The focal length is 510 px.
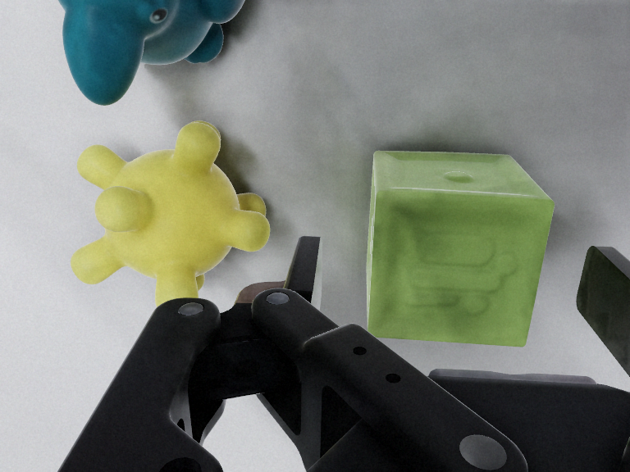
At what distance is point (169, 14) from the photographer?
5.80 inches

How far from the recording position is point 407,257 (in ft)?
0.546

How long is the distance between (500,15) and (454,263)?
9.3 cm

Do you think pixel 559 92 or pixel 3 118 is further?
pixel 3 118

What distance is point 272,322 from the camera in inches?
4.13

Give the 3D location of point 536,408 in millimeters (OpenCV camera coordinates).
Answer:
(37, 29, 84)

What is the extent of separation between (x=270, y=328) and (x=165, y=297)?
77mm

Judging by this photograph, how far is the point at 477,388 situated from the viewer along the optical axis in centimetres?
8.9

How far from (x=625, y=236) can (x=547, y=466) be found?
0.563ft

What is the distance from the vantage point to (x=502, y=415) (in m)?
0.083

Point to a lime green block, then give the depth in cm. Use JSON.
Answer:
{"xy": [445, 238], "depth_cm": 16.1}

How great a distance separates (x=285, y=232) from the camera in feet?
0.737

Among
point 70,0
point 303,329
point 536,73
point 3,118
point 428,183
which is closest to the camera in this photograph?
point 303,329

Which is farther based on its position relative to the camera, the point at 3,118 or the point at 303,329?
the point at 3,118

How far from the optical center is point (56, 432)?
285mm

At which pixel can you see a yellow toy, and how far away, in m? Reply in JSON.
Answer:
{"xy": [145, 208], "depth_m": 0.164}

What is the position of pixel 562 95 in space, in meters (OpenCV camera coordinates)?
(0.094, -0.053, 0.193)

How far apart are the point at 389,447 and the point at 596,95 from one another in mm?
172

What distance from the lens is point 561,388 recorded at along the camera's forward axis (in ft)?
0.293
